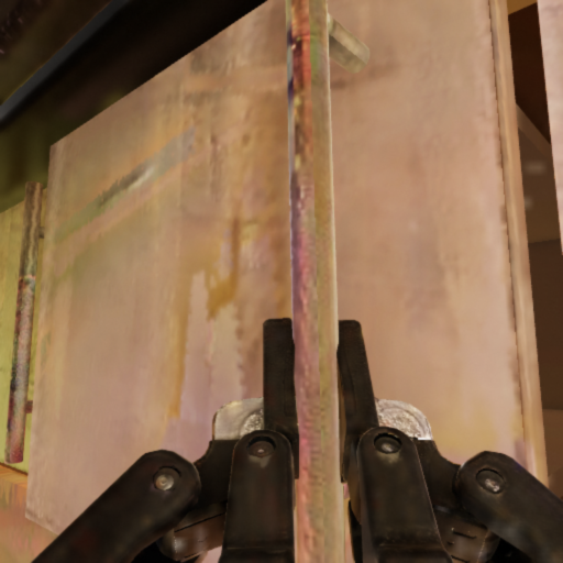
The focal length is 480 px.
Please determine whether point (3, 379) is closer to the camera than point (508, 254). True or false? false
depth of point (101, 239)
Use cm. 27.0cm
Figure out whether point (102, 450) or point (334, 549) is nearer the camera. point (334, 549)
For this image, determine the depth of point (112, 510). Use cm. 8.5cm
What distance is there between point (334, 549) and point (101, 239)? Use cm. 21.1cm
